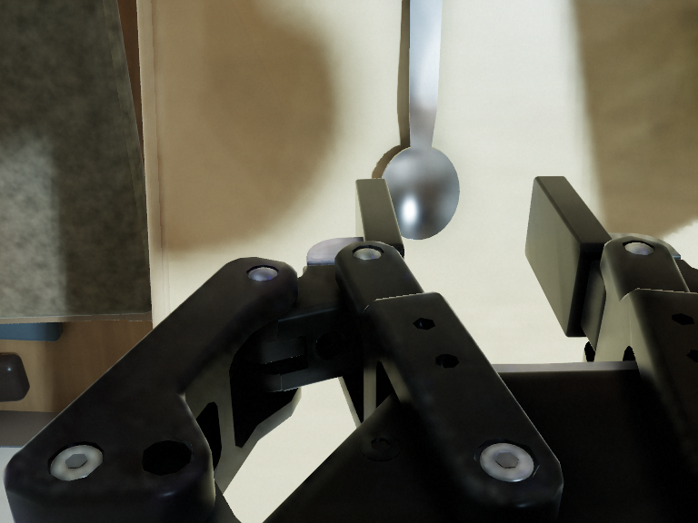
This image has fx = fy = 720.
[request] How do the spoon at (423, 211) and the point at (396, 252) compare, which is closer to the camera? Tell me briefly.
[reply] The point at (396, 252) is closer.
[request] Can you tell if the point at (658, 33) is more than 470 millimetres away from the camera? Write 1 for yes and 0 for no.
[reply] 0
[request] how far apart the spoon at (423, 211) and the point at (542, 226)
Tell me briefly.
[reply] Roughly 156 millimetres.
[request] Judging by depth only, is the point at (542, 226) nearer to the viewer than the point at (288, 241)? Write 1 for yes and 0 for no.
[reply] 1
